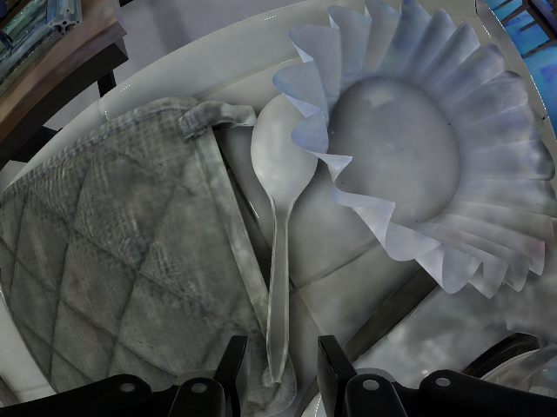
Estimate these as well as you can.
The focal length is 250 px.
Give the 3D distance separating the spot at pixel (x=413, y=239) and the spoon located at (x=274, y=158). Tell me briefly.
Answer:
Just about 67 mm.
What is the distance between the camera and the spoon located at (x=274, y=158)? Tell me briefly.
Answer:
That's 110 mm.
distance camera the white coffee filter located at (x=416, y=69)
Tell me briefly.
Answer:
Maybe 114 mm.
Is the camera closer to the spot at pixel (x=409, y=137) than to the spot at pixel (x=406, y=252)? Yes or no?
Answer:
no
